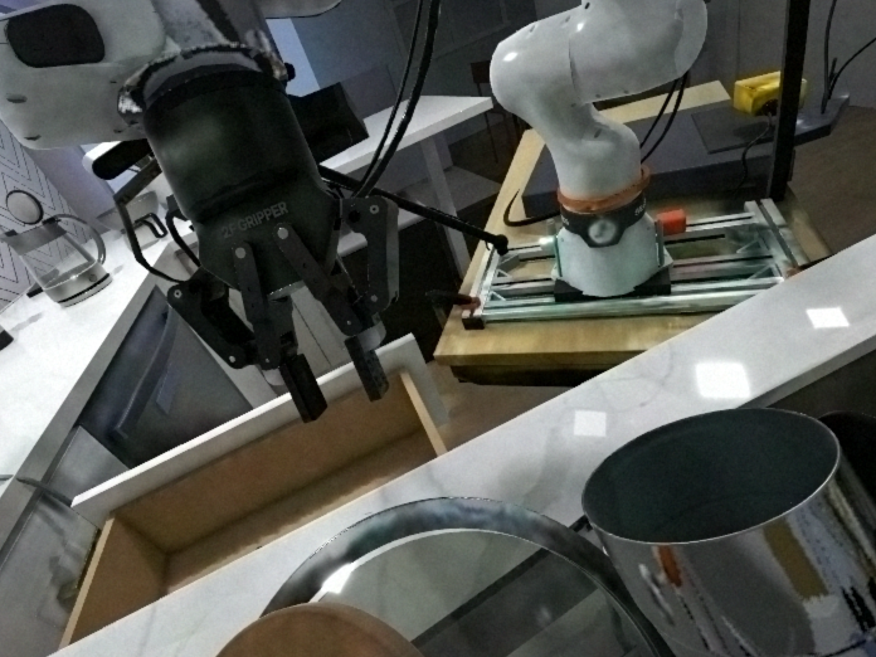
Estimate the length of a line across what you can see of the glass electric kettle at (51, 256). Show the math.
True size ≈ 22.0 cm
Opposite edges: (31, 274), (90, 225)
Size in pixels = √((90 − 31)² + (274 − 225)²) = 77 px
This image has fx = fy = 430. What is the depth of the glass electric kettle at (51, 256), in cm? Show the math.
Depth = focal length × true size / size in pixels = 430 × 22.0 / 77 = 122.9 cm
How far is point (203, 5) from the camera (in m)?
0.187
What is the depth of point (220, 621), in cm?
31.4
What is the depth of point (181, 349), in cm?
124.7
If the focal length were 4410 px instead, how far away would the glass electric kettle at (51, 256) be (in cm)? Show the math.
Depth = focal length × true size / size in pixels = 4410 × 22.0 / 77 = 1260.0 cm
